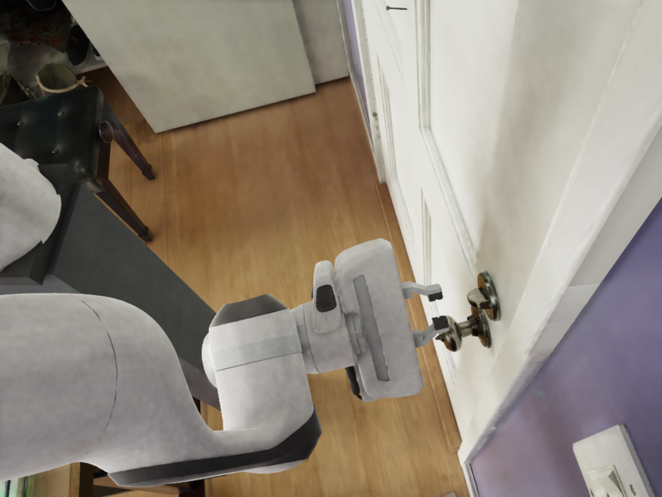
At what distance from the camera does the light switch located at (615,448) appear? Give it in m. Reply in plain English. -> Close to 0.37 meters.
At what distance from the camera does pixel (427,420) appear? Give it in m. Reply in plain English. -> Close to 1.58 meters.
At what distance from the camera does pixel (624,367) appear? Give it in m. Reply in plain English. -> Close to 0.34 meters.
At what distance from the camera does pixel (351,105) appear? Give it in m. Reply in plain English. -> Close to 2.15 meters.
At what distance from the camera does pixel (211,398) appear? Give it in m. Reply in plain English. -> Close to 1.44 meters.
At what distance from the camera does pixel (556,279) appear? Give it in m. Reply in plain English. -> Close to 0.36 meters.
which of pixel (278,68) and pixel (81,141) does the camera see from farther away
Reply in plain English. -> Pixel (278,68), it's more distant.
